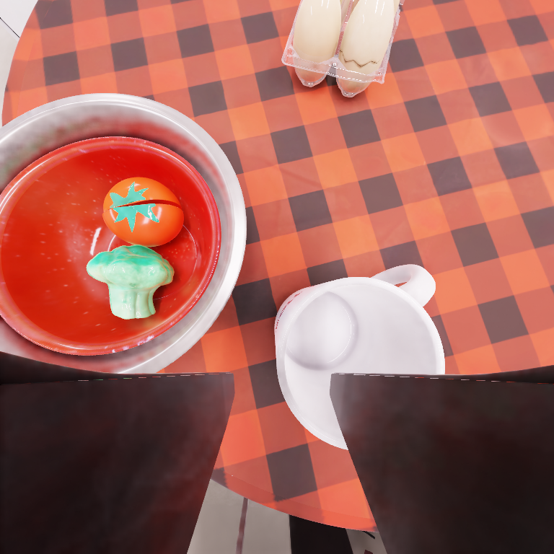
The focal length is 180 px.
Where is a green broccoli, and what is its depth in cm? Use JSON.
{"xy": [126, 277], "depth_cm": 13.2}
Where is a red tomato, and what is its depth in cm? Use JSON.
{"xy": [144, 227], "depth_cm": 14.8}
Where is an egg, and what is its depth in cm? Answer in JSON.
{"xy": [371, 43], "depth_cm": 16.2}
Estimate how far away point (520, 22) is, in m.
0.227
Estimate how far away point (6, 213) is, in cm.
13.2
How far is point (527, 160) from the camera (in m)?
0.206
